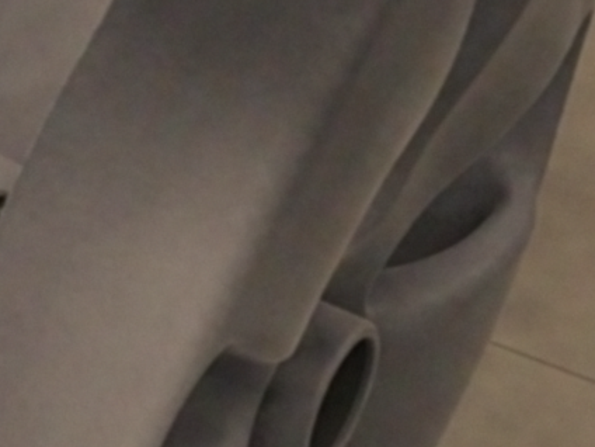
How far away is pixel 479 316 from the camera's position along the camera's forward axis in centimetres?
55.3

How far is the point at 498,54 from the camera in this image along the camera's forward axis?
1.556 ft

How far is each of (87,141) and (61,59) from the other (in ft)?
0.796

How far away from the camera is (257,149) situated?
1.106 feet

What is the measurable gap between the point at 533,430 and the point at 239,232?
141.7 cm

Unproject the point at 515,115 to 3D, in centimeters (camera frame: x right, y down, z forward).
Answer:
(5.0, -2.4, 51.9)

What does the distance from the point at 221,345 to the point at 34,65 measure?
242mm

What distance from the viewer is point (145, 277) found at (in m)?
0.332

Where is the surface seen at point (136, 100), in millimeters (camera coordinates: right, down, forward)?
(-24, -18, 341)

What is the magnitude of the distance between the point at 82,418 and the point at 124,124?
0.145ft

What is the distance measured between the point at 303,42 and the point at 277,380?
12.6 cm

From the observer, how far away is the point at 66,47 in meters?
0.579

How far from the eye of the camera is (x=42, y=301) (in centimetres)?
33.4

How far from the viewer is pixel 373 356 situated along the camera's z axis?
48.1 centimetres

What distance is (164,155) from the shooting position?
0.337 meters

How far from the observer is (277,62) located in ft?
1.121

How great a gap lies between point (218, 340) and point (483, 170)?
26.0cm

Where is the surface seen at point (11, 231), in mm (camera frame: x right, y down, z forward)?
(-43, 1, 339)
